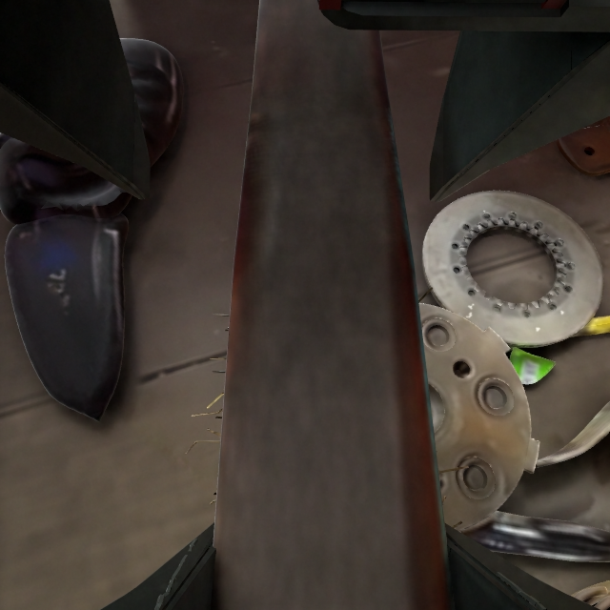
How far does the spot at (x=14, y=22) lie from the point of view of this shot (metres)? about 0.079m
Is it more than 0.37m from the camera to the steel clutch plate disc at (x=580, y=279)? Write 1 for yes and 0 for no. 0
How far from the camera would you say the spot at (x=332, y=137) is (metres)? about 0.112m
